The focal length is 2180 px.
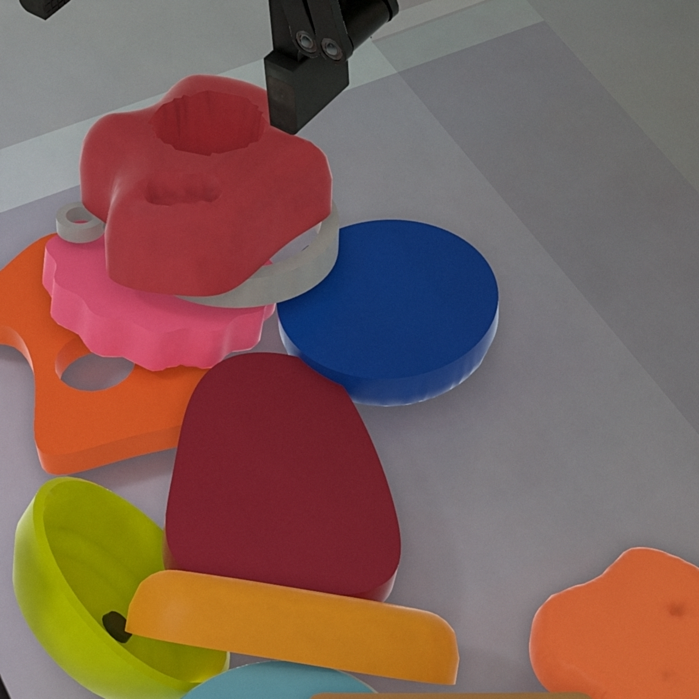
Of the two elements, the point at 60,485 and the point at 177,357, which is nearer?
the point at 60,485

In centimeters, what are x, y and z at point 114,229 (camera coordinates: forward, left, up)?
(46.7, 5.0, 2.6)

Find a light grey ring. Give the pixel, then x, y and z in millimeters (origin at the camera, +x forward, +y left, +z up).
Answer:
(299, 270), at (481, 11, 18)

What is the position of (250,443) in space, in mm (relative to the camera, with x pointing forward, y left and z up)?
(461, 21, -20)

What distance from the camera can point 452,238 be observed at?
1.646ft

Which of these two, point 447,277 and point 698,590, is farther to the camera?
point 447,277

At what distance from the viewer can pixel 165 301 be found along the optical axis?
484 millimetres

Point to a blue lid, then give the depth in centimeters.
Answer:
(424, 333), 48.2 centimeters

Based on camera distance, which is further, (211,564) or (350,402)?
(350,402)

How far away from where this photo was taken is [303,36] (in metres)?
0.426

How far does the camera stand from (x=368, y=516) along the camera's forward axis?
45.0 cm

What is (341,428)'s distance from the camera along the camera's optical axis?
46.8 cm

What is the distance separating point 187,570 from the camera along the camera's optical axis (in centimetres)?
43.2

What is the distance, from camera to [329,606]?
41.4 cm

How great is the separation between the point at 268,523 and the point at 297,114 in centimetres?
8.4

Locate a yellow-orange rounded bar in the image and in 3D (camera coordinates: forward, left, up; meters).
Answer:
[387, 638], at (0.412, -0.007, -0.055)

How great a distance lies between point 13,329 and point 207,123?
0.065m

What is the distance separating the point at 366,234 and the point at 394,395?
0.046 meters

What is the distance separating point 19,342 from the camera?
500mm

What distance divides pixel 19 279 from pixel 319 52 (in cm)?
11.7
